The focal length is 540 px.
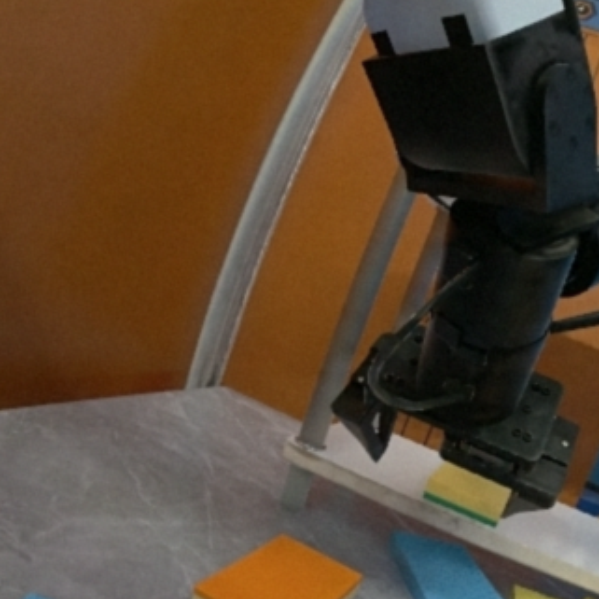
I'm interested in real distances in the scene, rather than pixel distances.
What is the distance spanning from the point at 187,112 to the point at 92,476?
452mm

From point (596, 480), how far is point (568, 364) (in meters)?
0.171

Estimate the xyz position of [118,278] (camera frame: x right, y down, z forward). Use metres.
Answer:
(-0.233, -0.033, 0.677)

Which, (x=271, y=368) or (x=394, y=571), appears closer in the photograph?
(x=394, y=571)

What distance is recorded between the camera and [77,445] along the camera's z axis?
47.1 centimetres

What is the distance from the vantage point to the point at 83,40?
498mm

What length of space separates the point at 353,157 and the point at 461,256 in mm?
680

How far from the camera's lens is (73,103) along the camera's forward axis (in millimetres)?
524

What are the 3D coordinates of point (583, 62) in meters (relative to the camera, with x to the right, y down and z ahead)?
(0.103, -0.100, 0.181)

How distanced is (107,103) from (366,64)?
444 mm

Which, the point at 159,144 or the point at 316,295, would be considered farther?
the point at 316,295

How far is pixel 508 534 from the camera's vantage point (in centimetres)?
38.5

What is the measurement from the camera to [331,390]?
464 millimetres

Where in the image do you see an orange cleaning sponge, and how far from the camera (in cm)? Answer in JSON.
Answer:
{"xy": [297, 588], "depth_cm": 30.9}

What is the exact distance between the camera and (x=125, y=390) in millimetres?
758

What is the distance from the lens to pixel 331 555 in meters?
0.408

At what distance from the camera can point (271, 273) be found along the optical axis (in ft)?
2.908

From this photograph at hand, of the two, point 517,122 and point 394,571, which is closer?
point 517,122
